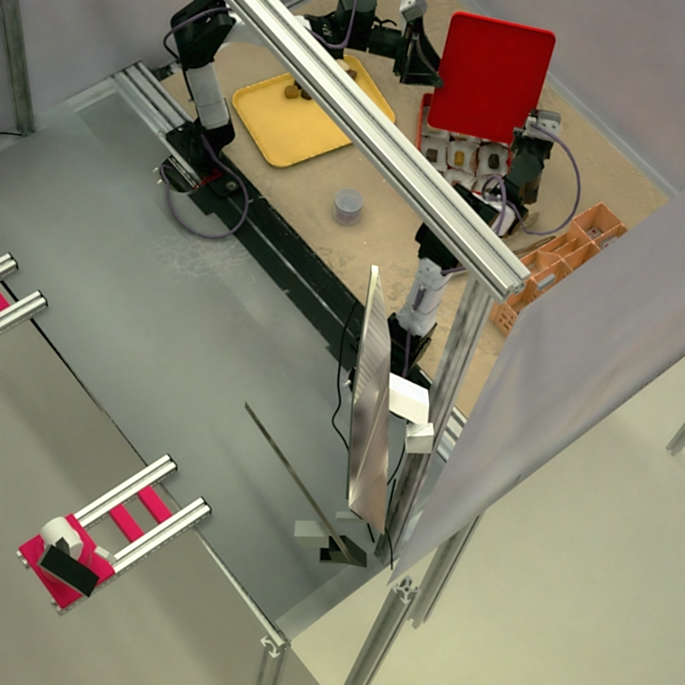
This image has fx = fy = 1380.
* **distance the white paper cup at (471, 152) to the red box lid at (487, 98):** 0.27 metres.
* **distance the spot at (533, 10) to the spot at (103, 343):** 1.21 metres.
* **distance the spot at (240, 489) to the spot at (410, 233):** 0.67 metres.
* **distance the spot at (248, 382) to the spot at (326, 326):** 0.20 metres.
* **the spot at (240, 489) depth from viewpoint:** 2.50 metres.
* **the red box lid at (487, 98) camera depth:** 2.69 metres.
* **depth reading for the white paper cup at (471, 152):** 2.95 metres.
